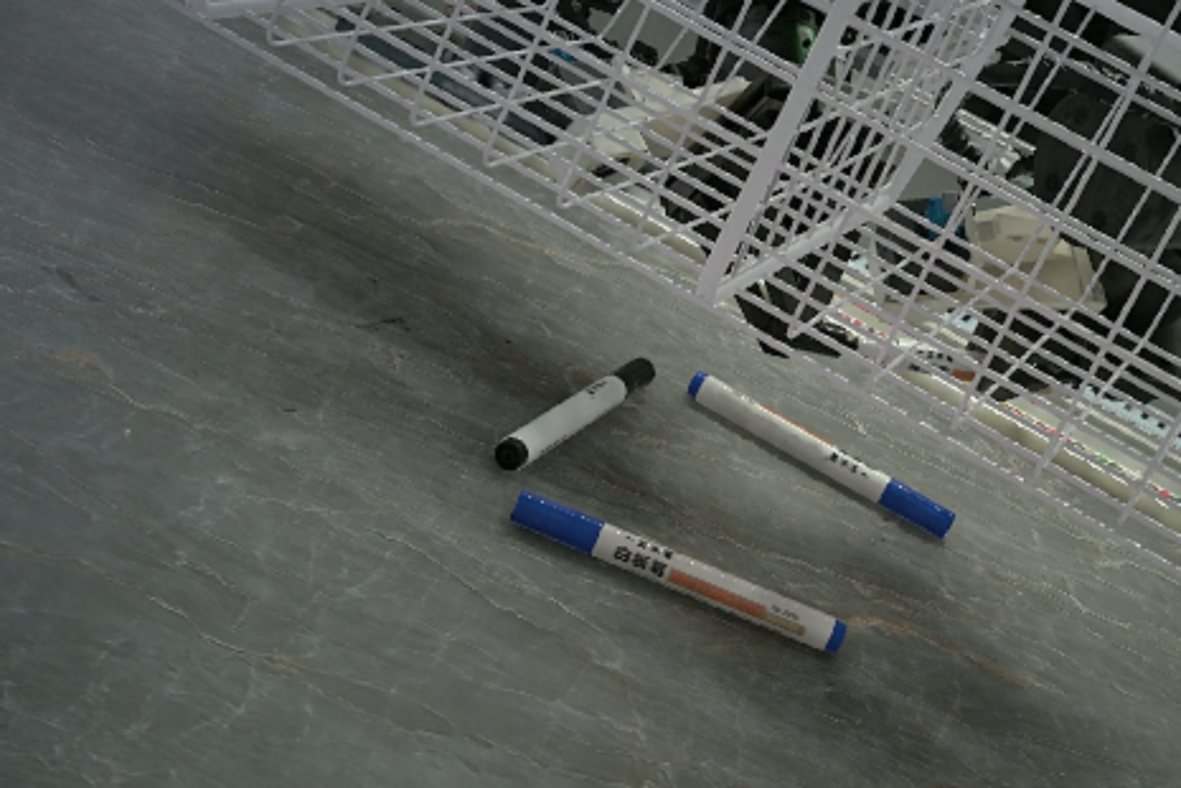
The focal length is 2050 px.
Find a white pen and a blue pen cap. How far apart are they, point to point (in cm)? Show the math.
White pen: pixel (836, 458), depth ≈ 93.9 cm
Blue pen cap: pixel (560, 519), depth ≈ 78.5 cm
Gap in the image plane ≈ 11.1 cm
Depth gap = 93.9 − 78.5 = 15.4 cm
Distance = √(gap in the image plane² + depth gap²) = √(11.1² + 15.4²) = 19.0 cm
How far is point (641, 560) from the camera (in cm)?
78.9
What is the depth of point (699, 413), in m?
0.948
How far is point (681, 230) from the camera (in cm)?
37.0
